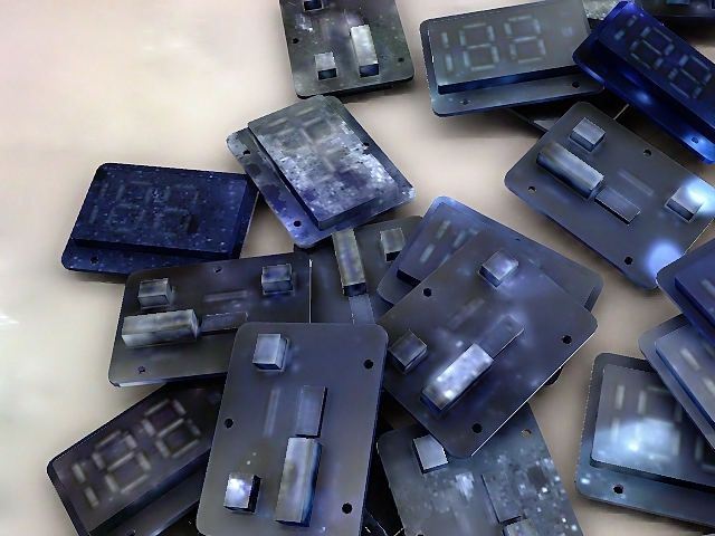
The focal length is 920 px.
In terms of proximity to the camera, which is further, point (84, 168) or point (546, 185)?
point (84, 168)

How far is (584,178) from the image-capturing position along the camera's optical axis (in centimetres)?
21.7

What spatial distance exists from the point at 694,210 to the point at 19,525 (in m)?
0.165

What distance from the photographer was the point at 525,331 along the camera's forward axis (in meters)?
0.193

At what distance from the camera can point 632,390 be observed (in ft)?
0.628

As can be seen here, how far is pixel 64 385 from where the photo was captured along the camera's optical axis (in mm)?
212

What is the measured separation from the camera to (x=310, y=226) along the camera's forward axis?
22.1 cm

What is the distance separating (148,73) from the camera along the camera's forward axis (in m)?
0.266

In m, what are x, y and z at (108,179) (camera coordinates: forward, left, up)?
(0.233, 0.063, 0.022)

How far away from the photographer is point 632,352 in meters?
0.206

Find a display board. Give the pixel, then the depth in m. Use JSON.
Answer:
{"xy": [596, 162], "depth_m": 0.224}

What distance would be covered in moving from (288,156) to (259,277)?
36 millimetres

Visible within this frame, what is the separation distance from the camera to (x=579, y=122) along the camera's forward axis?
0.229 metres

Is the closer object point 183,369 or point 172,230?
point 183,369

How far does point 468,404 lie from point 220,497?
0.052 metres

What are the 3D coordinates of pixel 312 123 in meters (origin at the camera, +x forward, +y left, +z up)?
(0.238, 0.012, 0.037)

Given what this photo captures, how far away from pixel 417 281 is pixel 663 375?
55 millimetres

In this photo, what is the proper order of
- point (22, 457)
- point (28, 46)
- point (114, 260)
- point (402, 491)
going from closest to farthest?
point (402, 491), point (22, 457), point (114, 260), point (28, 46)
